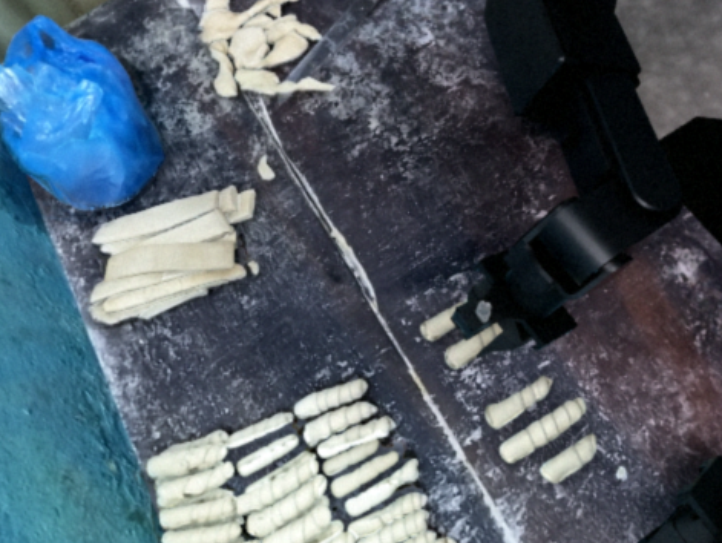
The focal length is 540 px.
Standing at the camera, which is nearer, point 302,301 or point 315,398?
point 315,398

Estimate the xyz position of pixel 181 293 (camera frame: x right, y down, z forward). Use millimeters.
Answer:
(-225, 28, 681)

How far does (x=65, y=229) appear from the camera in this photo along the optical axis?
2.507 feet

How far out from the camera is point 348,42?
0.772 m

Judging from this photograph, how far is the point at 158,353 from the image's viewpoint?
678 millimetres

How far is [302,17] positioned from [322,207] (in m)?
0.312

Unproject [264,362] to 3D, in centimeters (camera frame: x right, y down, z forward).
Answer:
(-11.6, 11.0, 64.8)

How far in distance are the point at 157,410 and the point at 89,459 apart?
0.332 ft

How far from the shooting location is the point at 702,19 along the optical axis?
156.0 cm

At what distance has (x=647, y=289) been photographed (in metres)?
0.591

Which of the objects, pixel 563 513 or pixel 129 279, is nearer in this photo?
pixel 563 513

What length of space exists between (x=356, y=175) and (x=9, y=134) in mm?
394

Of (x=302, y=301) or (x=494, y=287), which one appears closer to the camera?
(x=494, y=287)

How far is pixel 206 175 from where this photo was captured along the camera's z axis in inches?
29.43

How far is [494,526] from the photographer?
54.7 cm

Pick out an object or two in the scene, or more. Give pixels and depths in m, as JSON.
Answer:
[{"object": "dough strip", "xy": [207, 258], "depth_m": 0.671}, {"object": "dough roll", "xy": [276, 493], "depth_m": 0.566}, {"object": "blue plastic bag", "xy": [80, 126], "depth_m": 0.603}]

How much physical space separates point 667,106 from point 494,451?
134.2 centimetres

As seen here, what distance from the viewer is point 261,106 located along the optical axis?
0.766 m
